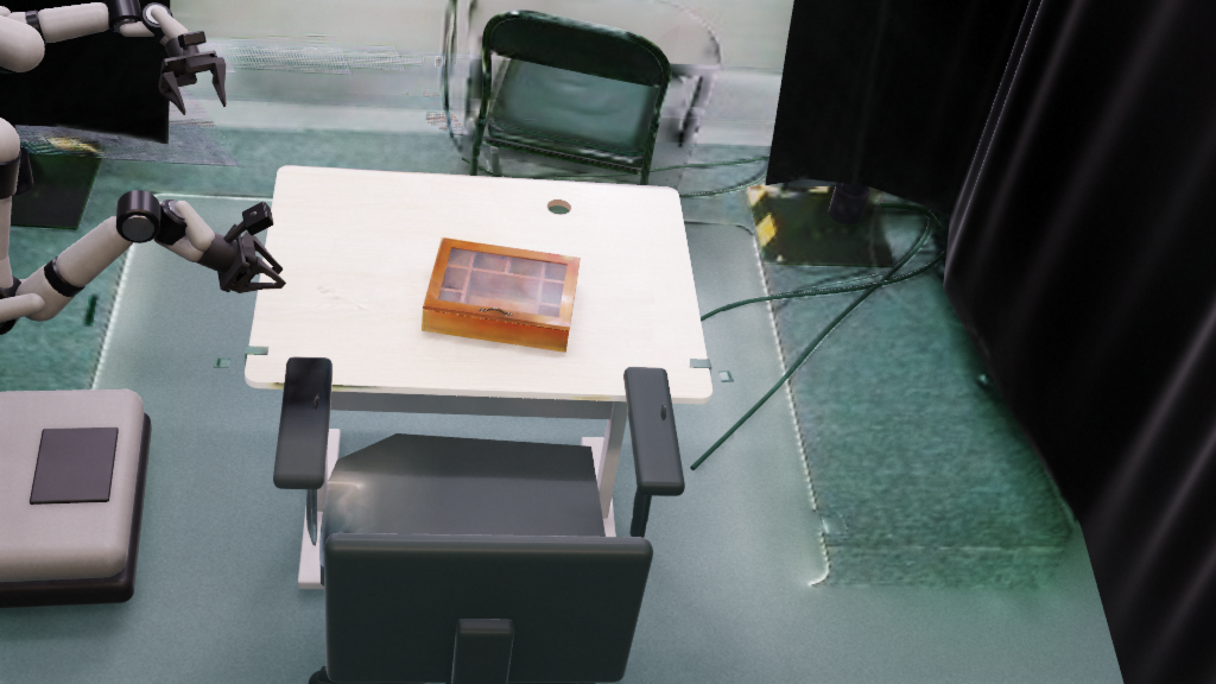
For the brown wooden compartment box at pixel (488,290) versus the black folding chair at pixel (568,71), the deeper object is the black folding chair.
